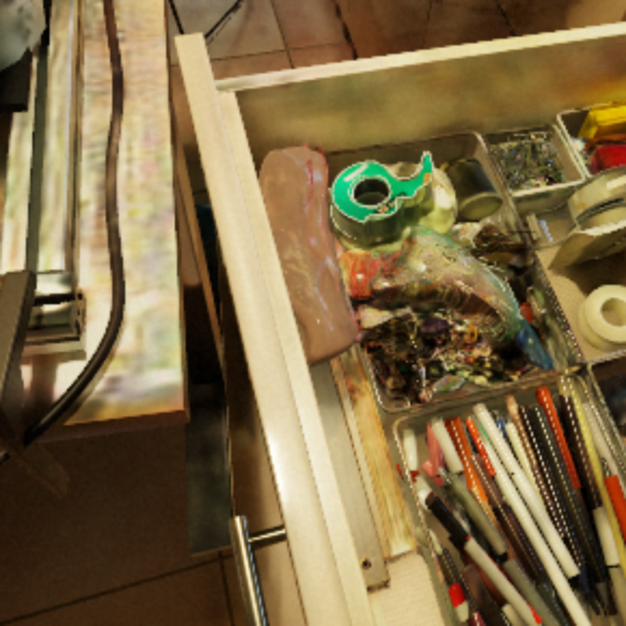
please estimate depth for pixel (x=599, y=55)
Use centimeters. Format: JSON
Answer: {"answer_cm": 55.3}
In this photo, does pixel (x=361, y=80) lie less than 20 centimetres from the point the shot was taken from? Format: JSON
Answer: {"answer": false}
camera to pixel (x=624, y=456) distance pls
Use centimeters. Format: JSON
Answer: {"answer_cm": 47.3}
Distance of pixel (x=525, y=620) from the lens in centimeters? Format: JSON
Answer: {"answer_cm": 44.1}
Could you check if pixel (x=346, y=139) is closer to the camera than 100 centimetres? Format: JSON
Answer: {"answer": true}
